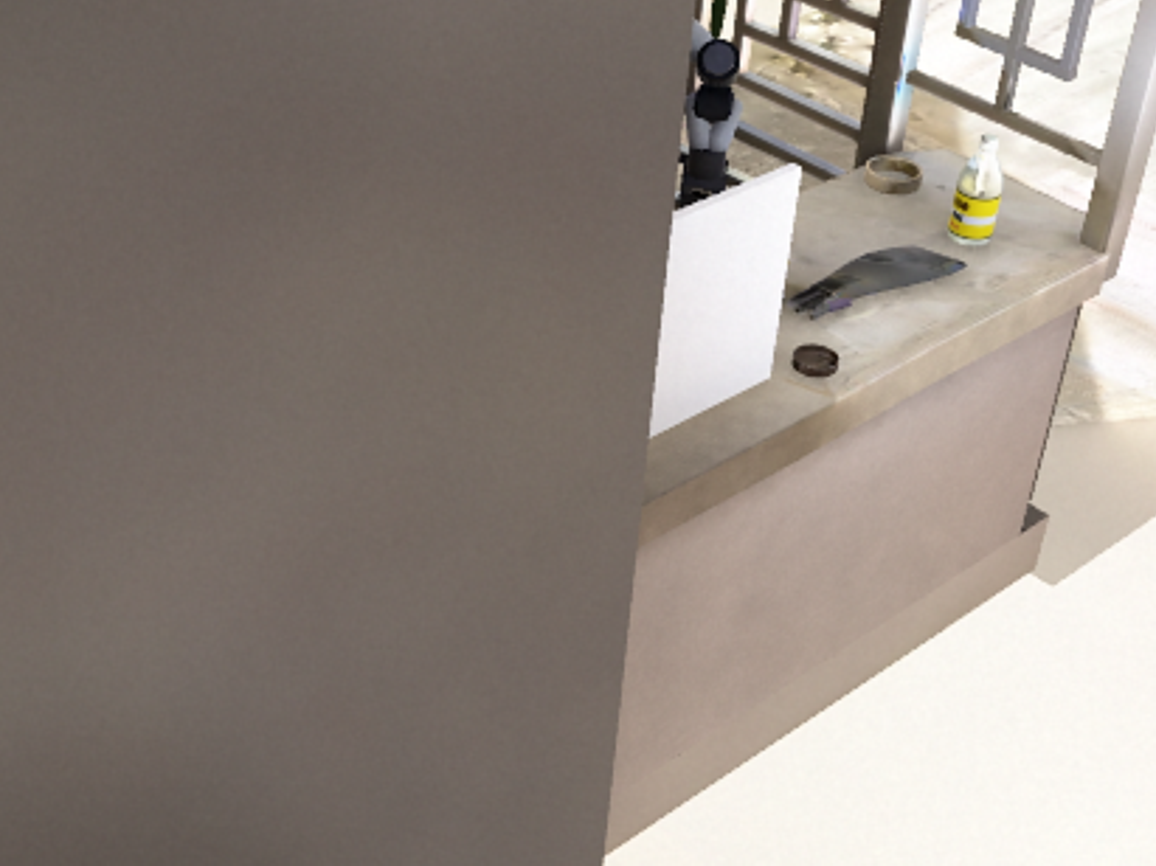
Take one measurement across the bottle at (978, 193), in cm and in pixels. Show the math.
Physical span ≈ 15.0 cm
Opposite edges: (966, 244), (988, 152)
Span in the image = √((988 − 966)² + (244 − 152)²) = 95 px
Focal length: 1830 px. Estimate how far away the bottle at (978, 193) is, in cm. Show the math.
Distance from the camera = focal length × physical span / span in the image = 1830 × 15.0 / 95 = 288.9 cm
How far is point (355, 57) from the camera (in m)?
1.521
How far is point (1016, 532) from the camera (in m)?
3.180
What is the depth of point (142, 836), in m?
1.809
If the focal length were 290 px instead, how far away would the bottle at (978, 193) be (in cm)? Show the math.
Distance from the camera = focal length × physical span / span in the image = 290 × 15.0 / 95 = 45.8 cm
